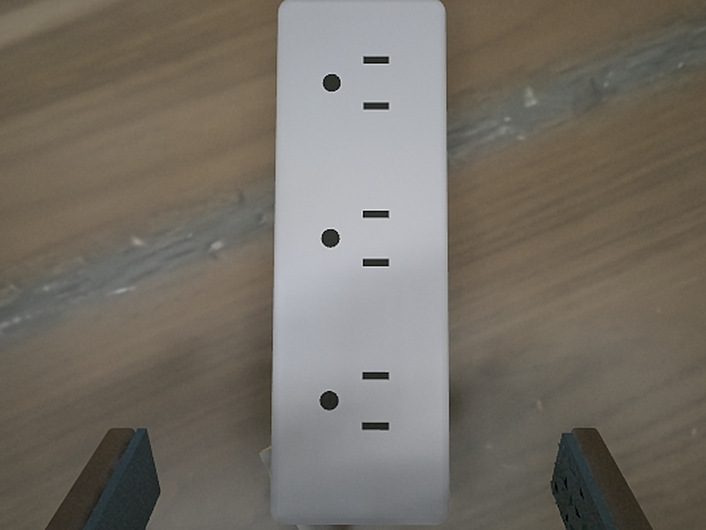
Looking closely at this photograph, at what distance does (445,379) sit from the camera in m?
0.143

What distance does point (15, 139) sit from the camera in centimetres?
20.0

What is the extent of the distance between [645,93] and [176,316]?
183mm

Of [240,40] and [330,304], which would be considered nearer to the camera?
[330,304]

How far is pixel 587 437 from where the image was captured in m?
0.122

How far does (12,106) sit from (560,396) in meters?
0.217

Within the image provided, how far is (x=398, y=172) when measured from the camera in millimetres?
147

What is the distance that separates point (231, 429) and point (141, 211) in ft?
0.269

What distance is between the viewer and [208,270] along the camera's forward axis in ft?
0.636

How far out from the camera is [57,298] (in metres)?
0.195

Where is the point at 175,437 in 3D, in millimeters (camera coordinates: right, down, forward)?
(-60, 59, 190)

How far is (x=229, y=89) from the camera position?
0.652 feet

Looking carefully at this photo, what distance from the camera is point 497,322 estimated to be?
0.189 meters

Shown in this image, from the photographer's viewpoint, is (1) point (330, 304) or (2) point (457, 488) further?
(2) point (457, 488)

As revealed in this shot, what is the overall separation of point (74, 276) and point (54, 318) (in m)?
0.016

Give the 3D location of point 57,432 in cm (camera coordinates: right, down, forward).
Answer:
(-10.0, 5.7, 19.1)

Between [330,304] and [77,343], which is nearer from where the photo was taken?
[330,304]
